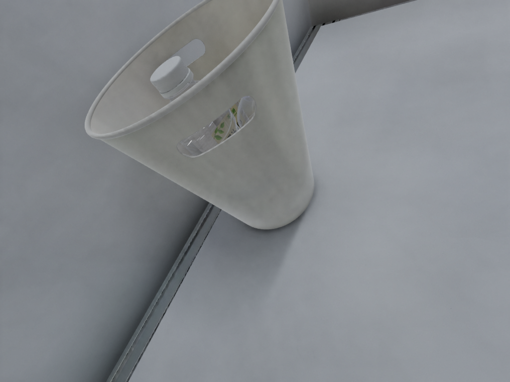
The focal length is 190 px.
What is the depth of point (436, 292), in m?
0.198
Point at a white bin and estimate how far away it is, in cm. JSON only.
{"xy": [257, 60], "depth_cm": 11.1}
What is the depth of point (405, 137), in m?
0.291
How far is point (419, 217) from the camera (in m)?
0.235
